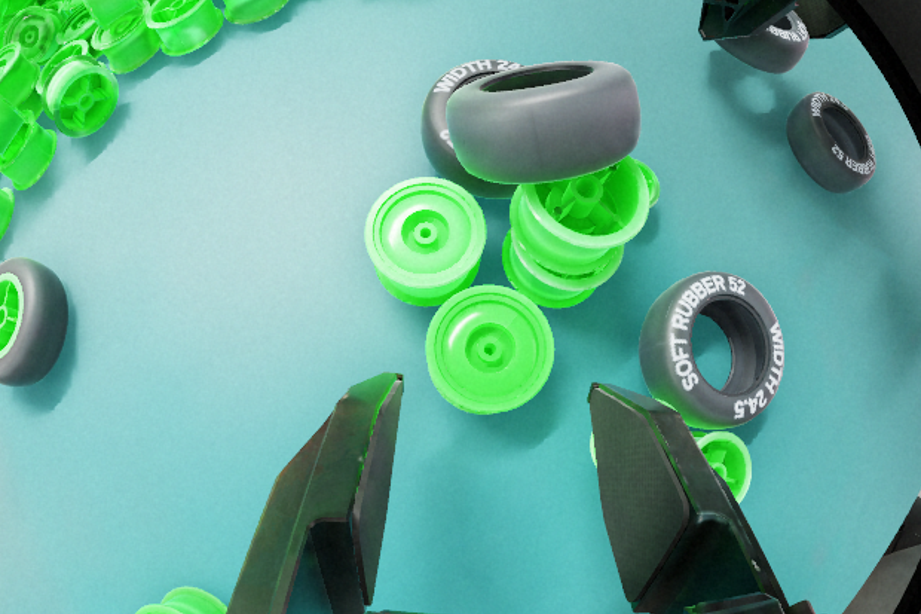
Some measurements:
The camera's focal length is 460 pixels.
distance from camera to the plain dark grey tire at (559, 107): 8.7 cm
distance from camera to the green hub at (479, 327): 12.5 cm
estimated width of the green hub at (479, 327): 3.3 cm
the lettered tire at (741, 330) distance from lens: 14.5 cm
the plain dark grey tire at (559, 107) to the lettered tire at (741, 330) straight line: 10.7 cm
